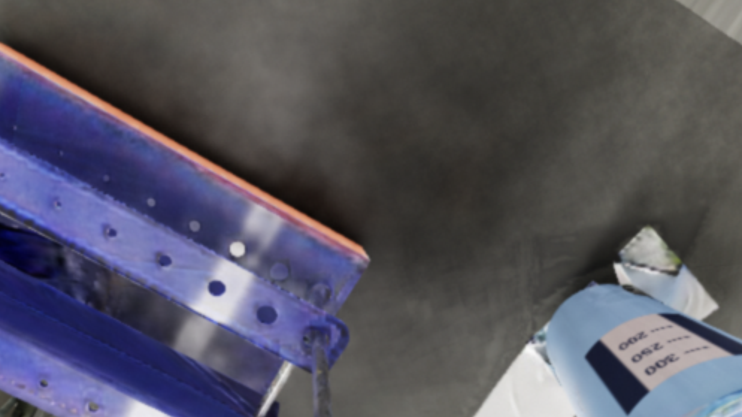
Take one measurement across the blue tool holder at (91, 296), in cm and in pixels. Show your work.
Real size ≈ 12.1 cm
Edge pixels: (17, 397), (147, 125)
Size in pixels = √((147 − 17)² + (397 − 125)²) = 301 px
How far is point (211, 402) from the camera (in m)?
0.268
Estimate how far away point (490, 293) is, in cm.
31.4
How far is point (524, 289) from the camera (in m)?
0.313
